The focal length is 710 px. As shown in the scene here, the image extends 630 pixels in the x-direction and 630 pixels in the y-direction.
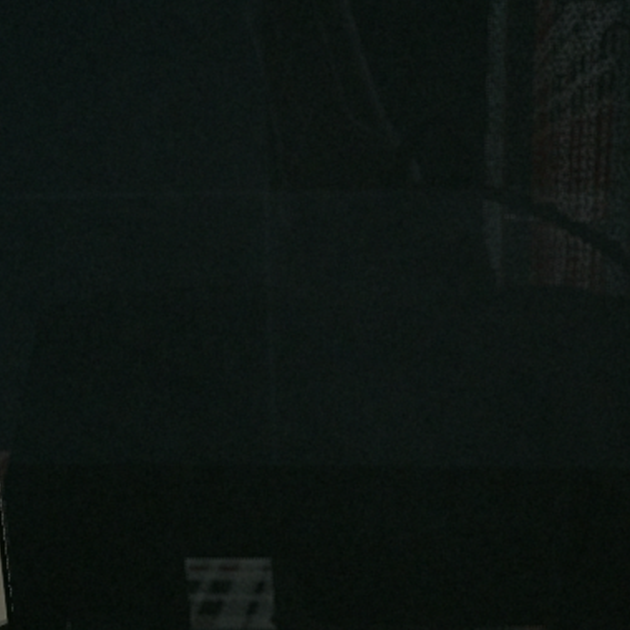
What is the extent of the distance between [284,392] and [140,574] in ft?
0.08

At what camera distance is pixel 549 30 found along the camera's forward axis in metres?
0.06

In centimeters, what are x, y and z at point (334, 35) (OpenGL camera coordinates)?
(0.2, 2.5, -6.5)

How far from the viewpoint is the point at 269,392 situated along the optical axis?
7.2 centimetres

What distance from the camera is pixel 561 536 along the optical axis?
7.2cm

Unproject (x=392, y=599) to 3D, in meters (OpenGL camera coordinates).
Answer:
(0.008, -0.030, -0.075)

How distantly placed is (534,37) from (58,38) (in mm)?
43

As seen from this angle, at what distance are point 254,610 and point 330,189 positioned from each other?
0.04 meters

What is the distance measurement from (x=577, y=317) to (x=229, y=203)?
0.04 meters

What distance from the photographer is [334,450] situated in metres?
0.07

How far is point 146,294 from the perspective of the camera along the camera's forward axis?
7.1 cm

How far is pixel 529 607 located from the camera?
74 millimetres

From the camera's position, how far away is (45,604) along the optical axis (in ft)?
0.26

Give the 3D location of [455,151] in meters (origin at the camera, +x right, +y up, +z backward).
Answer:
(0.013, 0.015, -0.066)

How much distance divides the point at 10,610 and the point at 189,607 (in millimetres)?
19

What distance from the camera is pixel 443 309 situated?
0.226ft

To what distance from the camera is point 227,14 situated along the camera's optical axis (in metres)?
0.07
